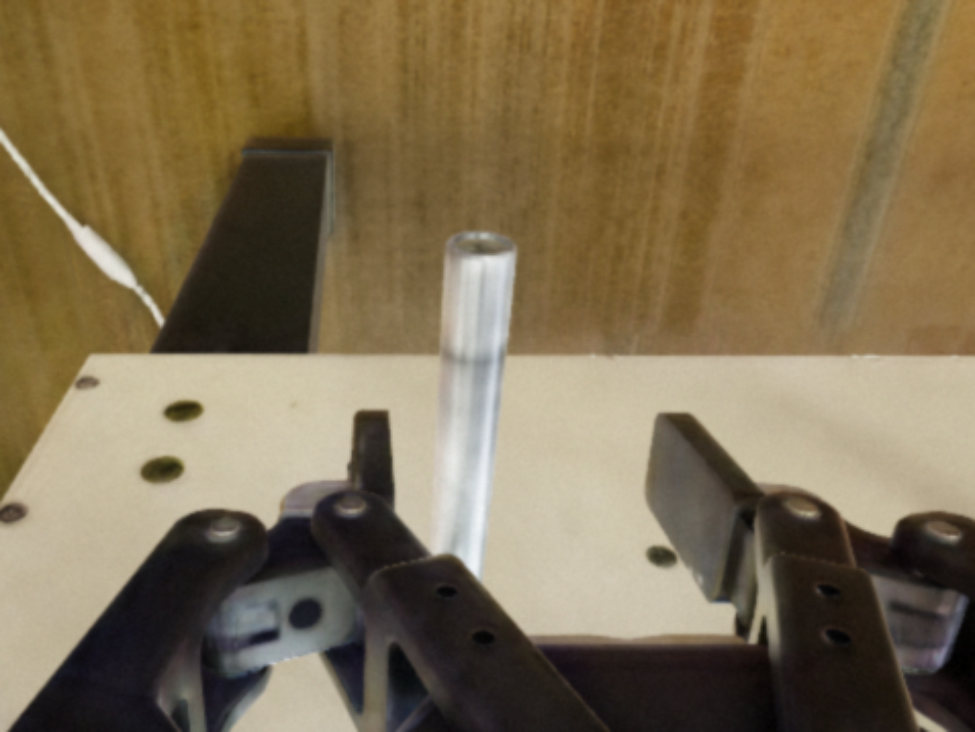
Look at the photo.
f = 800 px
side-to-side offset of the foosball rod @ (485, 305) from fingertips 6mm to the left
Tell me the distance from the viewpoint to the foosball rod @ (485, 305). 175mm
How far is pixel (516, 456) from the end effector fingertips? 236mm
